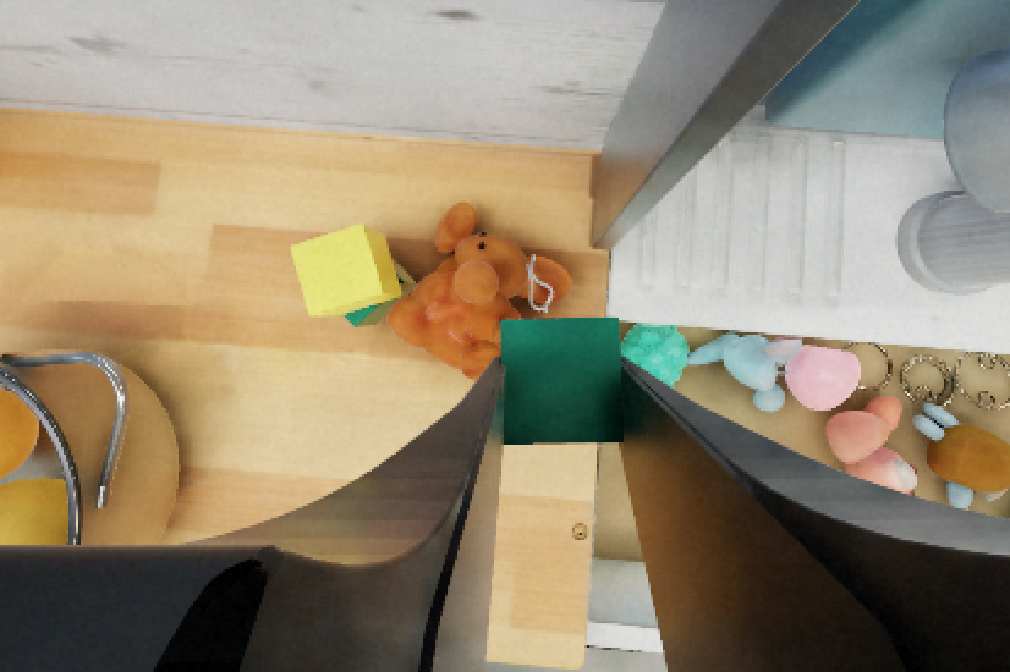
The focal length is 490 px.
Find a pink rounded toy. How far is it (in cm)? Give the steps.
Location: (818, 387)
Opposite edges: (816, 410), (826, 349)
Span in pixels = sqrt((826 - 816)**2 + (410 - 349)**2) = 62 px
Actual span ~ 3.8 cm
Depth = focal length * actual span / span in pixels = 490 * 3.8 / 62 = 30.0 cm
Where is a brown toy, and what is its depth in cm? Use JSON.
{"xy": [478, 270], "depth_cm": 19.3}
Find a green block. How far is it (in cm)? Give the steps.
Location: (573, 360)
Opposite edges: (559, 318), (563, 444)
Span in pixels = sqrt((563 - 559)**2 + (444 - 318)**2) = 126 px
Actual span ~ 2.9 cm
Depth = focal length * actual span / span in pixels = 490 * 2.9 / 126 = 11.3 cm
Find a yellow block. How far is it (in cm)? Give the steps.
Location: (353, 260)
Opposite edges: (300, 284), (391, 257)
Span in pixels = sqrt((391 - 300)**2 + (284 - 257)**2) = 95 px
Actual span ~ 3.6 cm
Depth = focal length * actual span / span in pixels = 490 * 3.6 / 95 = 18.6 cm
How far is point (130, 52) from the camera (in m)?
0.185
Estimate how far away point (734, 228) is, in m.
0.244
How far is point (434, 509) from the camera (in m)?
0.048
